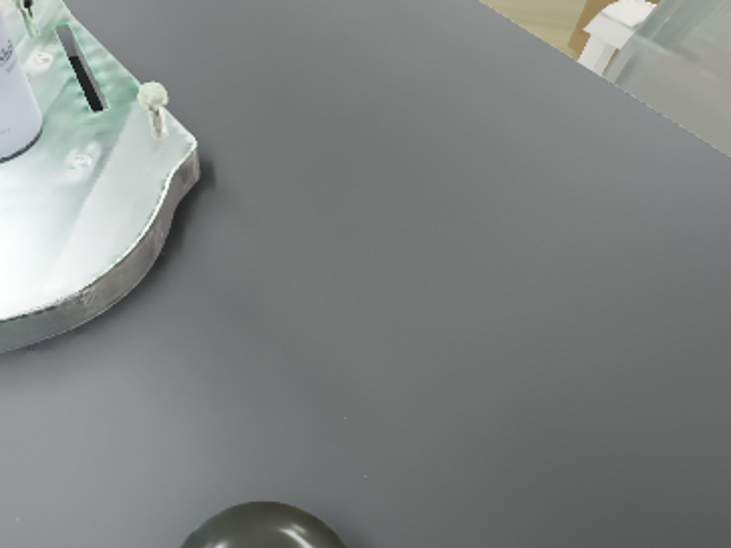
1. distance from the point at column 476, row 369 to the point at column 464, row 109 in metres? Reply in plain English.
The Euclidean distance from the point at column 476, row 369 to the point at column 464, row 109 measures 0.172 metres.
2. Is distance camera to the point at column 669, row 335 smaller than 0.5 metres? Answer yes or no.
yes
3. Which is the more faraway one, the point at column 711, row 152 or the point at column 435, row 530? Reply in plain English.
Checking the point at column 711, row 152 against the point at column 435, row 530, the farther from the camera turns out to be the point at column 711, row 152.
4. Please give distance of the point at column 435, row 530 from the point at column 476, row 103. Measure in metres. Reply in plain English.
The 3D distance between the point at column 435, row 530 and the point at column 476, row 103 comes to 0.244 metres.
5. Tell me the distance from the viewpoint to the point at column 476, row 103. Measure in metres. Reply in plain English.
From the viewpoint of this photo, the point at column 476, row 103 is 0.337 metres away.
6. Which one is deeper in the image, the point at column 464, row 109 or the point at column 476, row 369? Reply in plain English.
For the point at column 476, row 369 versus the point at column 464, row 109, the deeper object is the point at column 464, row 109.
